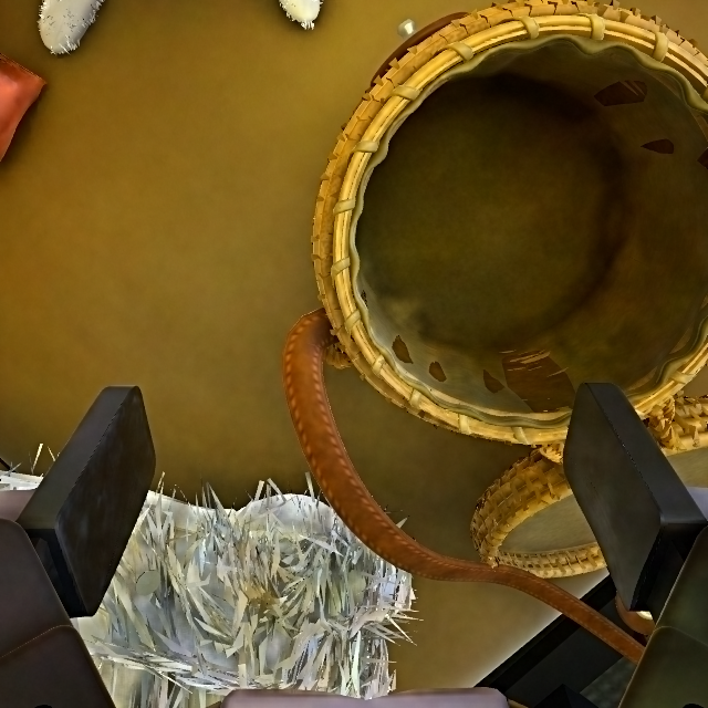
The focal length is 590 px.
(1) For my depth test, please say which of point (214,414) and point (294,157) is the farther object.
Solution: Point (214,414), by depth.
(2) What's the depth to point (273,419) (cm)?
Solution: 31.0 cm or so.
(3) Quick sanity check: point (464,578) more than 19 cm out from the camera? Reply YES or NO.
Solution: YES
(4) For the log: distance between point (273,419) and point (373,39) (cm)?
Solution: They're about 18.6 cm apart.
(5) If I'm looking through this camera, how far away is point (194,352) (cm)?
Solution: 30.3 cm.
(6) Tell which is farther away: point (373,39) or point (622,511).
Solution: Point (373,39) is the more distant one.
